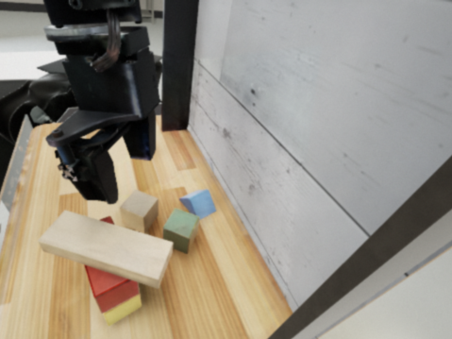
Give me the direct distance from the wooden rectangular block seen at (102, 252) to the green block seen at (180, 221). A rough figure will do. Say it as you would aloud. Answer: nine centimetres
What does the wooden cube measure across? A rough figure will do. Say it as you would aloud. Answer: four centimetres
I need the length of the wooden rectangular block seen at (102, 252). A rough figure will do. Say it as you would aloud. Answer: nine centimetres
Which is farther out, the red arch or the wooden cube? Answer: the wooden cube
